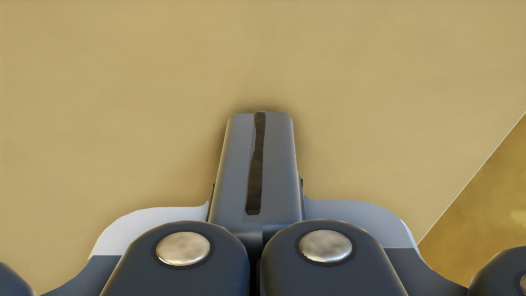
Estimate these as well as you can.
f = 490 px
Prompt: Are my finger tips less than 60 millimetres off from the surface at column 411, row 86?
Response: Yes.

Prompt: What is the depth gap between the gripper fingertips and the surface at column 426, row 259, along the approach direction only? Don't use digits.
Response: One hundred fifty-eight millimetres.

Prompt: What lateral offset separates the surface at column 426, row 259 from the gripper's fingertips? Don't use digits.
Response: Right ninety-nine millimetres.

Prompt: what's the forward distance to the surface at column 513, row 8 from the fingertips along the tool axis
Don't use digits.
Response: Eight millimetres.

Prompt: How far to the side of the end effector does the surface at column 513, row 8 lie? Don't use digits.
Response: Right forty-five millimetres.

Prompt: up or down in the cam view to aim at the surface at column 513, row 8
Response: Up.

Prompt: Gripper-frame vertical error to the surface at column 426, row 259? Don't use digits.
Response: Down one hundred forty-seven millimetres.

